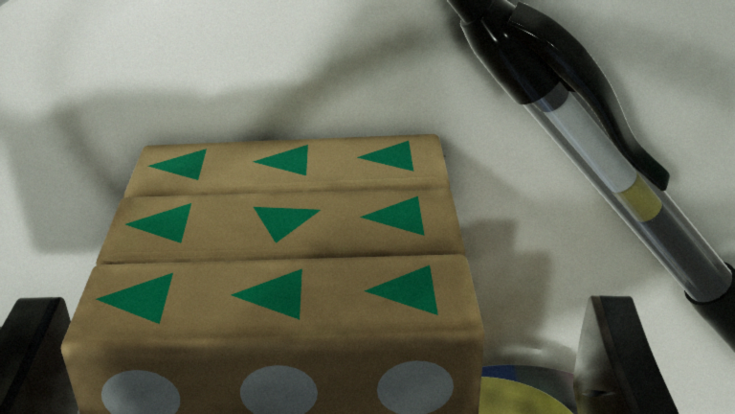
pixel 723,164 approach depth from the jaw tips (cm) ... 2.2
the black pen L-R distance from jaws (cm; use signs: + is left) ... -3.8
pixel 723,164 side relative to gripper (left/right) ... right
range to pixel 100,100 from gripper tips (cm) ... 5.3
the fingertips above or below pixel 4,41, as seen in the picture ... below
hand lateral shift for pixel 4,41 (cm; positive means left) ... 5.5
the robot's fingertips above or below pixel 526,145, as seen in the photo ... below
